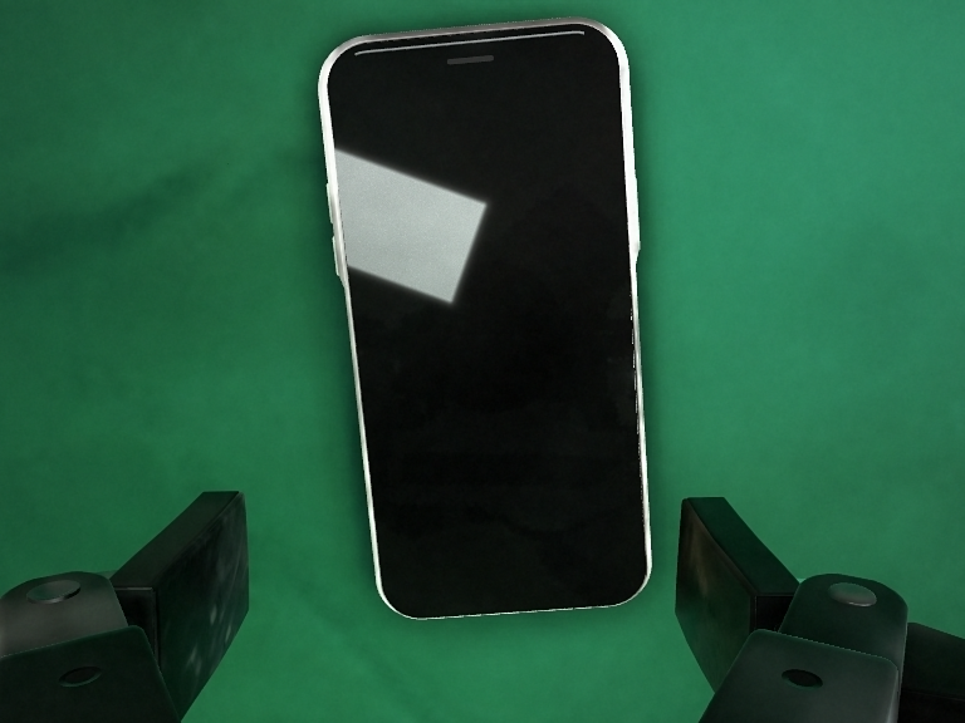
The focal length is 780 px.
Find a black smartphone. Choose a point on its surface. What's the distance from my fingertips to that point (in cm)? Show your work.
Where the fingertips would meet: at (465, 533), depth ≈ 13.8 cm
Black smartphone: at (513, 401), depth ≈ 19.6 cm
Forward = object depth - fingertip depth = 19.6 - 13.8 = 5.8 cm
Right of the fingertips ≈ 1.1 cm
Down from the fingertips ≈ -2.1 cm
Distance = sqrt(forward^2 + right^2 + down^2) = sqrt(5.8^2 + 1.1^2 + (-2.1)^2) = 6.3 cm
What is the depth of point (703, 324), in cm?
20.2
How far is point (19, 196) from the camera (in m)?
0.195
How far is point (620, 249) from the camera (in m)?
0.189
